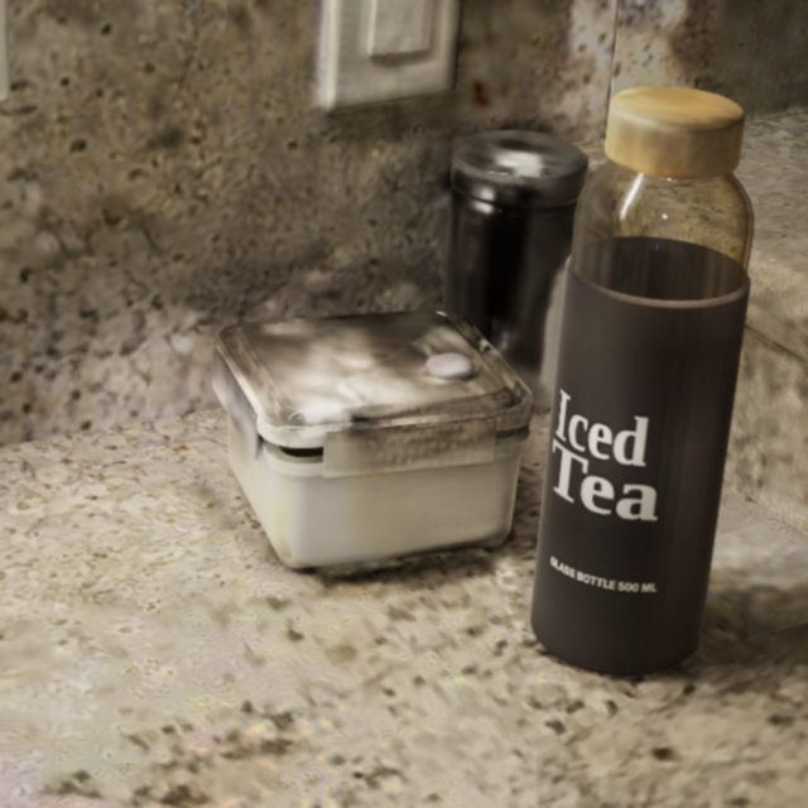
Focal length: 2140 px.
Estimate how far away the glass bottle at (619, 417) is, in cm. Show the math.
Physical size ≈ 6.9 cm
Edge pixels: (550, 410), (729, 429)
Apparent size = √((729 - 550)² + (429 - 410)²) = 180 px
Depth = focal length · physical size / apparent size = 2140 · 6.9 / 180 = 82.0 cm
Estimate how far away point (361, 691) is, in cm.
83.8
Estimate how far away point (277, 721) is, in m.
0.815
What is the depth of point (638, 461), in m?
0.815
